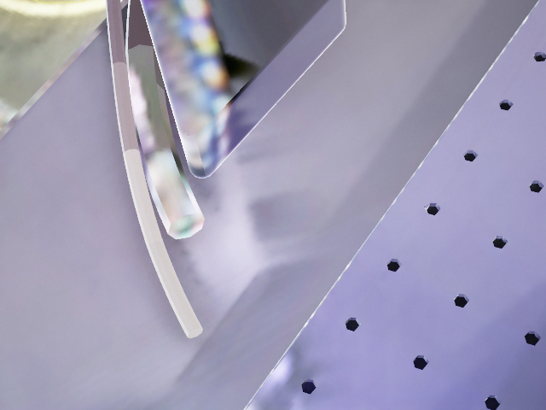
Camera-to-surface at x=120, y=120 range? 16.3 inches
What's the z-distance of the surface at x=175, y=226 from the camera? 15.5 inches
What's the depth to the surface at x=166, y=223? 15.5 inches
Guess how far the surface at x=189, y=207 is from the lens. 15.5 inches
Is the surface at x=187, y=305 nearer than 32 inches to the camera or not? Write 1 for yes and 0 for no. 1
